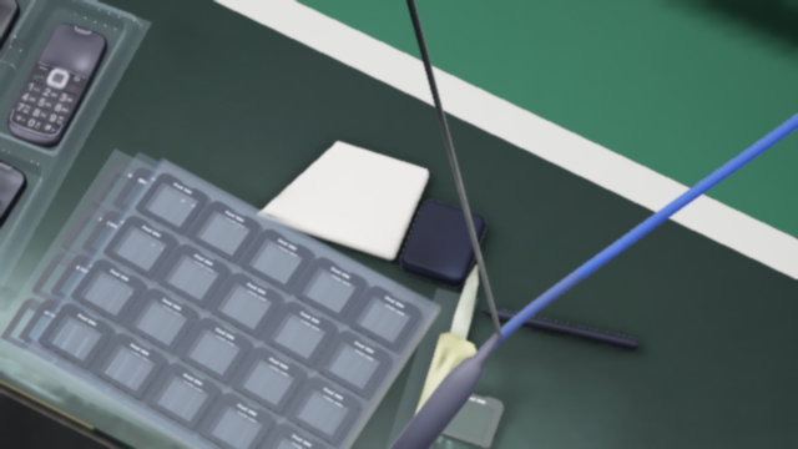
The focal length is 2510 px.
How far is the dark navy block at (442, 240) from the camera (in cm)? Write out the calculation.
True span ≈ 7.0 cm
Endpoints: (429, 280), (454, 206)
Span in the image = √((454 − 429)² + (280 − 206)²) = 78 px
Depth = focal length × true span ÷ span in the image = 2510 × 7.0 ÷ 78 = 225.3 cm
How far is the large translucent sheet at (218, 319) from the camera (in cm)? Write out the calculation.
True span ≈ 28.2 cm
Endpoints: (93, 248), (371, 406)
Span in the image = √((371 − 93)² + (406 − 248)²) = 320 px
Depth = focal length × true span ÷ span in the image = 2510 × 28.2 ÷ 320 = 221.2 cm
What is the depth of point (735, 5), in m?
2.270
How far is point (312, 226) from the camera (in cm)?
216.9
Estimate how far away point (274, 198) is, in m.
2.183
